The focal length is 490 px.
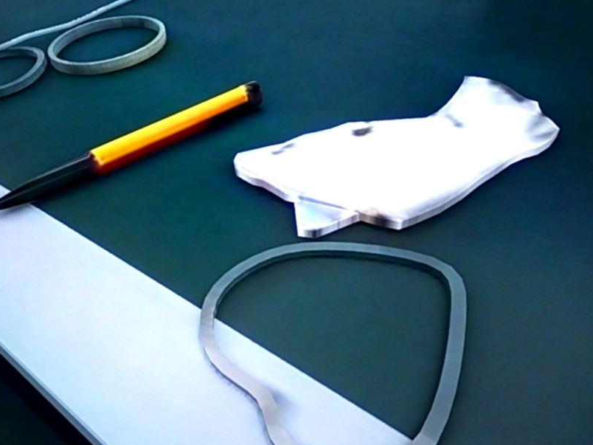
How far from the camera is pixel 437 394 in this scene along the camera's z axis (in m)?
0.13

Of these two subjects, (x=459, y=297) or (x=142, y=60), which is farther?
(x=142, y=60)

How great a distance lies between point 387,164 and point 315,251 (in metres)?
0.05

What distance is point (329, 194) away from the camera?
186mm

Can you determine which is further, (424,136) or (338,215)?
(424,136)

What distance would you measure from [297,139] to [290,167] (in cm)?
2.2

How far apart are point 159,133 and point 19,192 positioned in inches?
2.60

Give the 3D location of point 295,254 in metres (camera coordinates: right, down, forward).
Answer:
(-0.001, 0.011, 0.170)

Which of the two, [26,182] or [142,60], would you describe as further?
[142,60]

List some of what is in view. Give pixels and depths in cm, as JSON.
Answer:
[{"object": "crumpled white cloth", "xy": [411, 189], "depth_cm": 18.9}, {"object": "grey ring", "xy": [133, 58], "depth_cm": 30.3}, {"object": "grey rubber band", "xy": [266, 403], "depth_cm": 12.5}]

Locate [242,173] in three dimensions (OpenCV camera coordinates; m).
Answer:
(-0.023, -0.020, 0.203)

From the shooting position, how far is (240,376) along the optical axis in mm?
131

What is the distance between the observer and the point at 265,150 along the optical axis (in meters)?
0.21

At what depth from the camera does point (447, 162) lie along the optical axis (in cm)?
20.1

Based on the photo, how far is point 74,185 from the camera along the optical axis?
20.8cm

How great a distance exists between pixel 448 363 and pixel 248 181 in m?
0.11

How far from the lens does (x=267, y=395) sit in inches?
5.00

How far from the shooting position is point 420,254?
16.6 centimetres
